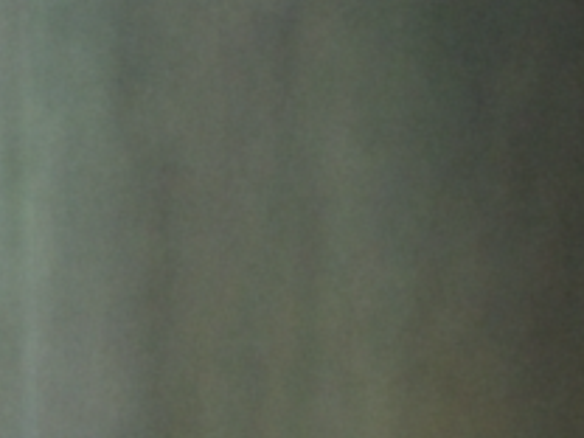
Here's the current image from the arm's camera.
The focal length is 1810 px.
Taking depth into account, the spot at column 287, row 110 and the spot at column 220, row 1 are 4mm apart.
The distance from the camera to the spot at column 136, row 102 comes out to 59mm.
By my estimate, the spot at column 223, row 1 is 59mm from the camera.
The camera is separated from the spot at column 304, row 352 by 55mm.
